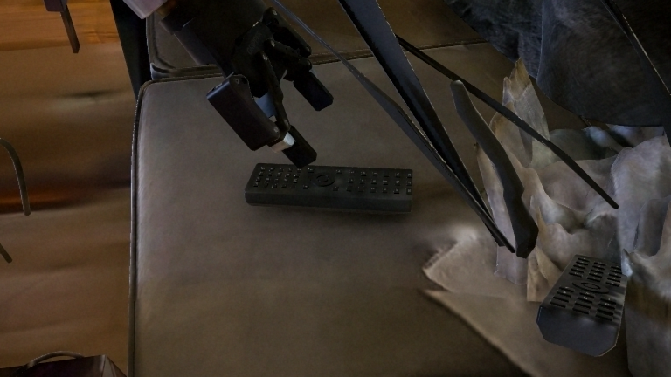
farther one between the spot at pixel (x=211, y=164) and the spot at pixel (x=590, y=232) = spot at pixel (x=211, y=164)
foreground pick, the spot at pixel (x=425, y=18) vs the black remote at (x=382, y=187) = black remote at (x=382, y=187)
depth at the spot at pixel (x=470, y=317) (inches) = 19
